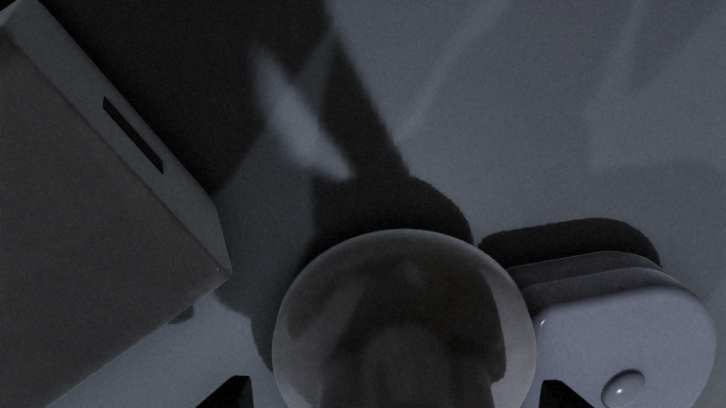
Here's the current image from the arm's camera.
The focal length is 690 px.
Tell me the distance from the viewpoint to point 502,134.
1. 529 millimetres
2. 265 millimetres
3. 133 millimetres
3
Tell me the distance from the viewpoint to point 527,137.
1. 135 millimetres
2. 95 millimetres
1
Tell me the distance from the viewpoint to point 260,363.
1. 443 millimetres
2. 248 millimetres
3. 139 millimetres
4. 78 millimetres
3
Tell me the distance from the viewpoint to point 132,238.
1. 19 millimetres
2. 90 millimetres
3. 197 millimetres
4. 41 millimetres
2
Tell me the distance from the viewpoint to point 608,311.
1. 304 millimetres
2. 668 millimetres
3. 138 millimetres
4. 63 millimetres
3
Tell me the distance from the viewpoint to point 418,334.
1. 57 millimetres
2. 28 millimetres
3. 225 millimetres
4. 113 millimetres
4
